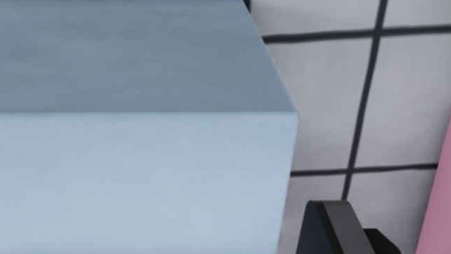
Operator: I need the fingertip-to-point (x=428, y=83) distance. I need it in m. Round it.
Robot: 0.11 m
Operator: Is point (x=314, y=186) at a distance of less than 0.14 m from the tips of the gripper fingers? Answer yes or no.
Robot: yes
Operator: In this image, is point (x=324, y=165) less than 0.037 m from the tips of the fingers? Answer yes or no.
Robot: no
